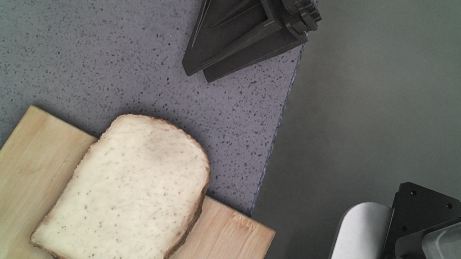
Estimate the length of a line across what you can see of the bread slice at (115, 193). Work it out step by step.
Real span ≈ 10.6 cm
Edge pixels: (76, 167), (185, 240)
Span in pixels = √((185 - 76)² + (240 - 167)²) = 131 px
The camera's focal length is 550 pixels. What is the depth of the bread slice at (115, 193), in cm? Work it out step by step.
Depth = focal length · real span / span in pixels = 550 · 10.6 / 131 = 44.5 cm
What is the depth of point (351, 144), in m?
1.393
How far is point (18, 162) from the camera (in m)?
0.455
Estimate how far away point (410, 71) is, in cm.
145.7
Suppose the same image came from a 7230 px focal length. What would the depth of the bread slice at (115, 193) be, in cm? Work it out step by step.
Depth = focal length · real span / span in pixels = 7230 · 10.6 / 131 = 585.0 cm
